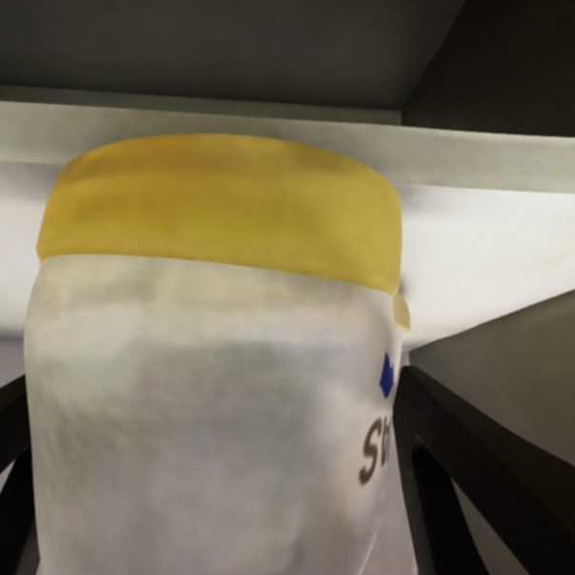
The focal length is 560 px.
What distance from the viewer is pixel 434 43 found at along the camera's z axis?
1.256 feet

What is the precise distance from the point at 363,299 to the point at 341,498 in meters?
0.030

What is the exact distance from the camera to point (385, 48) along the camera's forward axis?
1.274 feet

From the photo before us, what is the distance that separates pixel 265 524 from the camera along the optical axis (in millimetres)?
75

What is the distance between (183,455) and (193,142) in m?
0.043

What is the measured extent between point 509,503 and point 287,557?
0.030m

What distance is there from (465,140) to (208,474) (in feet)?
0.326

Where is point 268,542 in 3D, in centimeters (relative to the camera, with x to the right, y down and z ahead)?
(-0.3, 3.4, 7.5)

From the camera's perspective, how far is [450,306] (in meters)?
0.263

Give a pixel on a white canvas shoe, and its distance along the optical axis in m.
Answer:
[154,371], 0.071 m

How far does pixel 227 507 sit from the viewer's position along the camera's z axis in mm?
72

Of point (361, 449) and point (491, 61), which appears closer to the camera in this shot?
point (361, 449)

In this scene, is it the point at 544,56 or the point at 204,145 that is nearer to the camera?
the point at 204,145

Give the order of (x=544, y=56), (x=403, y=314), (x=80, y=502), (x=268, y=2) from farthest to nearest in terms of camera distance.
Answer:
(x=268, y=2) > (x=544, y=56) > (x=403, y=314) > (x=80, y=502)

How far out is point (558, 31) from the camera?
248 mm

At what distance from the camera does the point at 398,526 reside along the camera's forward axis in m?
0.389

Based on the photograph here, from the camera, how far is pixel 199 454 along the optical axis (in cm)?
7.2

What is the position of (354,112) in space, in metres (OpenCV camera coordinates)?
(0.054, -0.144, 0.458)
